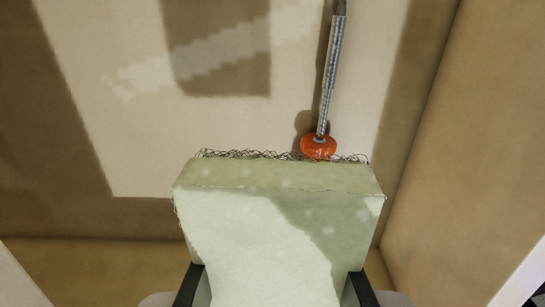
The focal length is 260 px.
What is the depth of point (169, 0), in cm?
17.8
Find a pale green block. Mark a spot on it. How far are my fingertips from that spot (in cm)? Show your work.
Where the fingertips would meet: pixel (275, 252), depth ≈ 12.5 cm
Pale green block: pixel (293, 222), depth ≈ 8.5 cm
Forward = object depth - fingertip depth = 8.5 - 12.5 = -4.0 cm
Right of the fingertips ≈ 0.6 cm
Down from the fingertips ≈ -2.5 cm
Straight-line distance = √(forward² + right² + down²) = √((-4.0)² + 0.6² + (-2.5)²) = 4.8 cm
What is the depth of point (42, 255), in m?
0.289
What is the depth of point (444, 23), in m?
0.181
